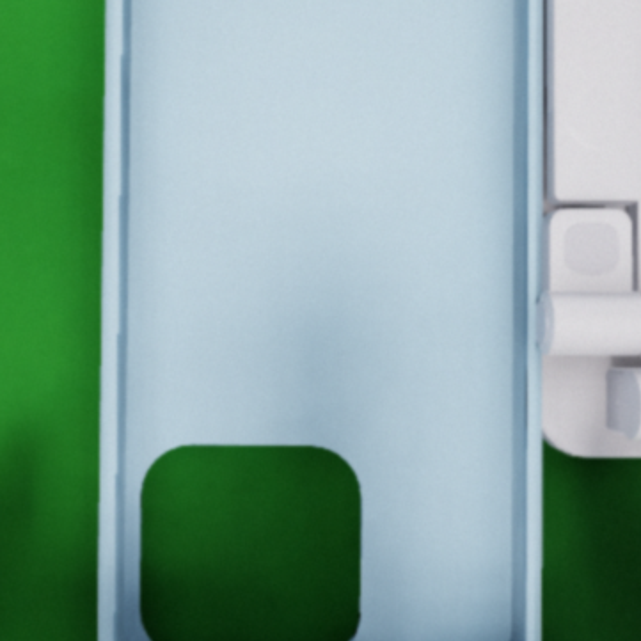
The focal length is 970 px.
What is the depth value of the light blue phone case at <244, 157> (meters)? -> 0.169 m.
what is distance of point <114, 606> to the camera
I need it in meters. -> 0.159 m.
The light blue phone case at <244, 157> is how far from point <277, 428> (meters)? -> 0.048 m.
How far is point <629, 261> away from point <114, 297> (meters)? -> 0.085 m.
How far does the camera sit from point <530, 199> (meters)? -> 0.163 m.
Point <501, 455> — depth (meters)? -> 0.172 m.
